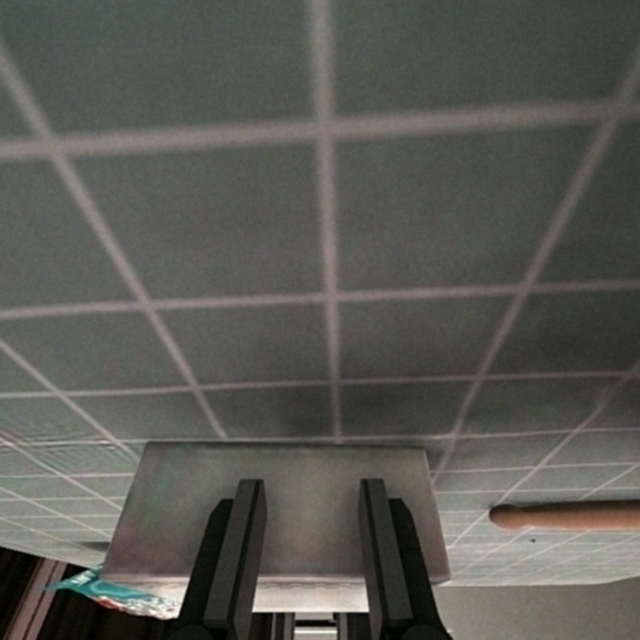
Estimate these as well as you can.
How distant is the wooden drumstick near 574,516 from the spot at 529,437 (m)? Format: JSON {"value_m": 0.108}
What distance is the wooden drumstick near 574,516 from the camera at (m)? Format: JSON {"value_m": 0.198}
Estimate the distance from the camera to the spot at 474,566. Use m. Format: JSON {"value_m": 0.393}
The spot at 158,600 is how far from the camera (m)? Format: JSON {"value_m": 0.283}
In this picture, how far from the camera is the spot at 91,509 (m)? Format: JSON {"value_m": 0.220}
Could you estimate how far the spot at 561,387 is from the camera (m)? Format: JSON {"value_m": 0.115}
